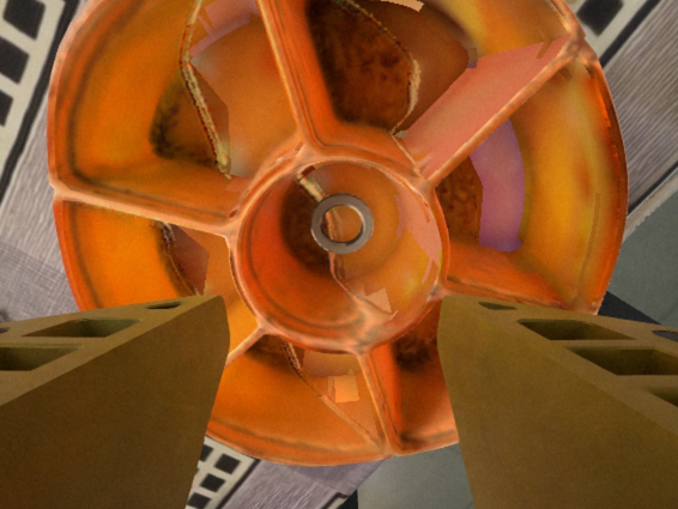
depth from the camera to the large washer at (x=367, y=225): 6.6 inches
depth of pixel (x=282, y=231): 6.7 inches
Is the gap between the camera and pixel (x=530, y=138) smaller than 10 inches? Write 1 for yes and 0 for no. 1
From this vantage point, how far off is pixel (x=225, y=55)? 5.8 inches
